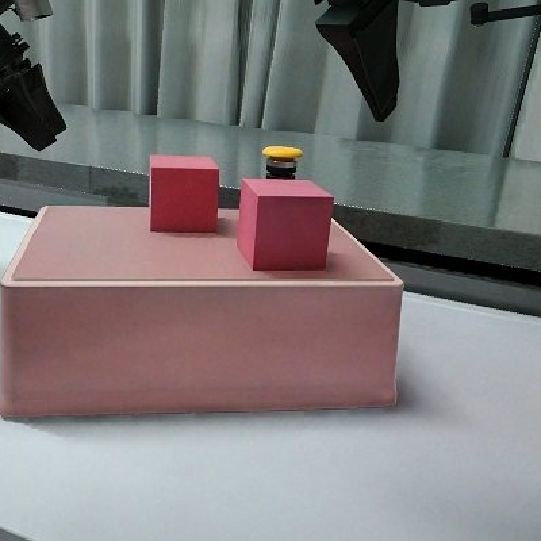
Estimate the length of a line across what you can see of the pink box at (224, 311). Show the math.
Real size ≈ 29.4 cm
Edge pixels: (0, 311), (401, 311)
Size in pixels = 401 - 0 = 401 px
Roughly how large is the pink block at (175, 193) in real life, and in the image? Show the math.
Real size ≈ 6.1 cm
Edge pixels: (150, 193), (219, 193)
Size in pixels = 219 - 150 = 69 px
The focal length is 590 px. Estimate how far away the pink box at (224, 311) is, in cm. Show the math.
Distance = focal length × real size / size in pixels = 590 × 29.4 / 401 = 43.3 cm
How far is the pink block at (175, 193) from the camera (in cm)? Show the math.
Distance = focal length × real size / size in pixels = 590 × 6.1 / 69 = 52.2 cm
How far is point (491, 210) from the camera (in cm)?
73.1
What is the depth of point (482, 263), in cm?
105.6
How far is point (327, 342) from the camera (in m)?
0.454
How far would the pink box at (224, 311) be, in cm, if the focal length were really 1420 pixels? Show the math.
Distance = focal length × real size / size in pixels = 1420 × 29.4 / 401 = 104.1 cm
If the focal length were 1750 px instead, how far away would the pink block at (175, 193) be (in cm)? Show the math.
Distance = focal length × real size / size in pixels = 1750 × 6.1 / 69 = 154.7 cm
